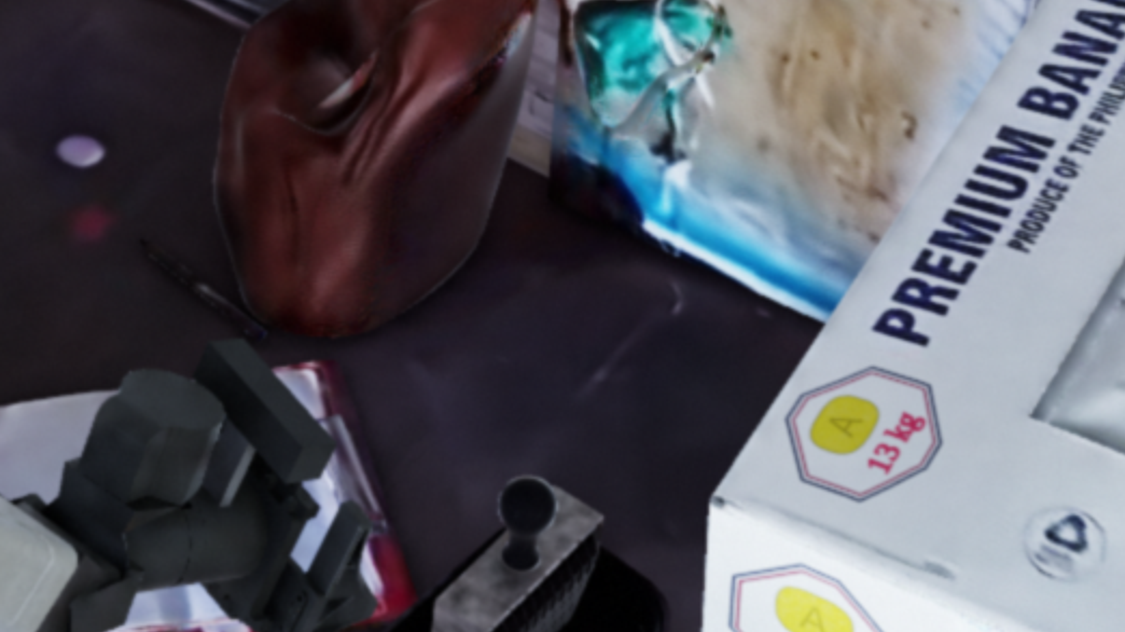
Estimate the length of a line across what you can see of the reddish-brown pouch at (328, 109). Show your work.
Actual size ≈ 19.2 cm
Edges: (227, 84), (508, 154)
Size in the image = √((508 − 227)² + (154 − 84)²) = 290 px
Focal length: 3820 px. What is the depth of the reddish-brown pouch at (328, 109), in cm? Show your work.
Distance = focal length × actual size / size in the image = 3820 × 19.2 / 290 = 252.9 cm
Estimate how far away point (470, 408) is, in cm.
254.3
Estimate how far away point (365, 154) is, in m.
2.452
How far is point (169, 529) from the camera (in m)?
2.055
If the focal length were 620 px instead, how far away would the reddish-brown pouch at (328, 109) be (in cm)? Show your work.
Distance = focal length × actual size / size in the image = 620 × 19.2 / 290 = 41.0 cm
